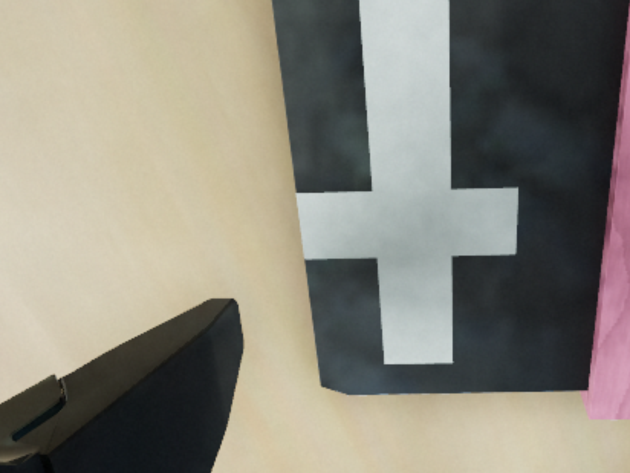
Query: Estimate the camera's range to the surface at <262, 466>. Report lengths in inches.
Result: It's about 5.9 inches away.
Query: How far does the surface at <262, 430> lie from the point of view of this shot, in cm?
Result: About 14.7 centimeters from the camera.
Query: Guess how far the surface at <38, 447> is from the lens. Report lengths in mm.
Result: 67 millimeters or so.
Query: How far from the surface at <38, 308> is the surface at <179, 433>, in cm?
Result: About 6.0 centimeters apart.
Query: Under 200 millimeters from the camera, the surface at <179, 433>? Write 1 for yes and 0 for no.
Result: 1
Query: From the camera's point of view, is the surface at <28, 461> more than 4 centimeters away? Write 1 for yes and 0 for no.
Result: 1
